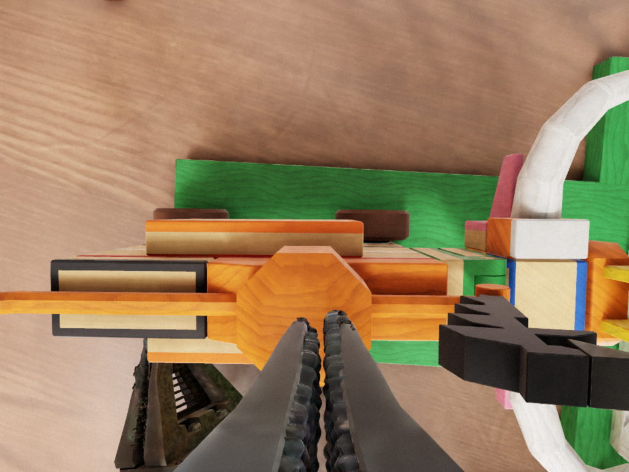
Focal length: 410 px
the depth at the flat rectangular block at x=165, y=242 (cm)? 17.7
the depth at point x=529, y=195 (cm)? 17.9
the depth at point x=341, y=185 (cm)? 31.0
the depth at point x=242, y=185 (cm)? 31.2
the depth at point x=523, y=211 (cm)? 18.1
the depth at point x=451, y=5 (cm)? 32.3
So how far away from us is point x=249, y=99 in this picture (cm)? 33.1
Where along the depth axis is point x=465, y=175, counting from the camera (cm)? 30.8
